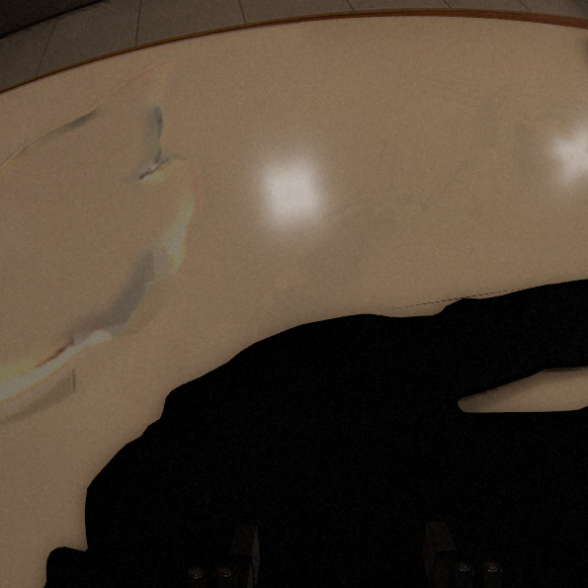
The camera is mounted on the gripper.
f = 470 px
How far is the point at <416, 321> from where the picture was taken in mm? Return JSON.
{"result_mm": 249}

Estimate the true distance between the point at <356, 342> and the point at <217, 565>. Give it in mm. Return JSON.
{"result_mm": 138}

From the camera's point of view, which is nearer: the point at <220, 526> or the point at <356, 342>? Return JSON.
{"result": "point at <220, 526>"}

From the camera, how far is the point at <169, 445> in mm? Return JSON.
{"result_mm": 230}

